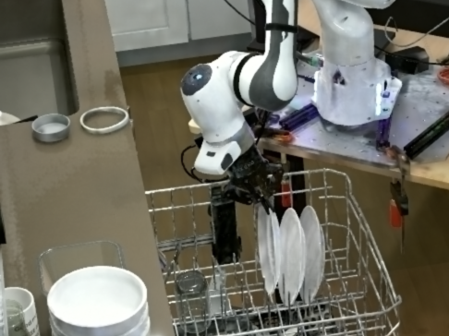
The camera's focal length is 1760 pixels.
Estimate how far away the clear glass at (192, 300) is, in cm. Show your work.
Physical span: about 6.8 cm
Edge pixels: (175, 303), (210, 299)
Apparent span = sqrt((210 - 175)^2 + (303 - 299)^2) = 35 px
Depth = focal length * physical span / apparent span = 1760 * 6.8 / 35 = 341.9 cm
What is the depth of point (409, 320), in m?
4.471
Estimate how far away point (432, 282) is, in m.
4.600
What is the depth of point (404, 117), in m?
3.887
